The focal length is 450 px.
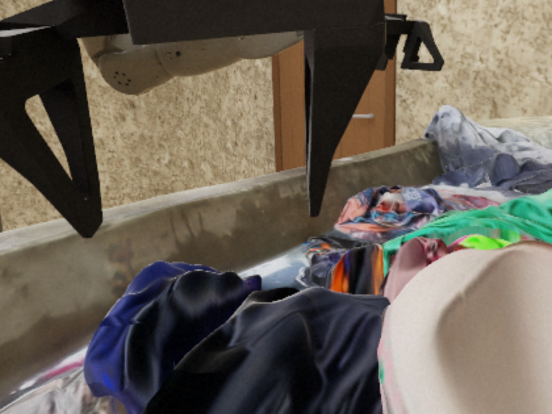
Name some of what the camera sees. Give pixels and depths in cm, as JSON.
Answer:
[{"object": "grey garment", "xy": [468, 157], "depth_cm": 73.2}]

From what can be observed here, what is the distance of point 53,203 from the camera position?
16.2cm

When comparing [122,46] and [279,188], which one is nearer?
[279,188]

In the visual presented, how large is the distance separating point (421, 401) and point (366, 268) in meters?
0.155

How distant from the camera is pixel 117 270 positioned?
345 mm

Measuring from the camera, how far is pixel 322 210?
524mm

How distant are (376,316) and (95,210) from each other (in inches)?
6.11

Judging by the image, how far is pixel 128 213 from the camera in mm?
375

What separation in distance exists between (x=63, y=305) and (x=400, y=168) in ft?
1.610

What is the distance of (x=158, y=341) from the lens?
254 millimetres

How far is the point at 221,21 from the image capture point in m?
0.118

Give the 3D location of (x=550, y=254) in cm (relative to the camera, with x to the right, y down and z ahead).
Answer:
(13.7, 2.3, 23.0)

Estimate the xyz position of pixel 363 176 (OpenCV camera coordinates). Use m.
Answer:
(0.116, -0.041, 0.597)

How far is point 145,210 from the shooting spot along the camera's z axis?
382mm

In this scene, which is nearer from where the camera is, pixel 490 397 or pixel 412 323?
pixel 490 397

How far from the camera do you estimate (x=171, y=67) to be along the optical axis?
0.807 m

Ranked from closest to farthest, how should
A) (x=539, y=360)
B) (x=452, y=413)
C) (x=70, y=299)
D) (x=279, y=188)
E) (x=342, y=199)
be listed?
(x=452, y=413) < (x=539, y=360) < (x=70, y=299) < (x=279, y=188) < (x=342, y=199)

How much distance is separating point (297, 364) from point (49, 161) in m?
0.127
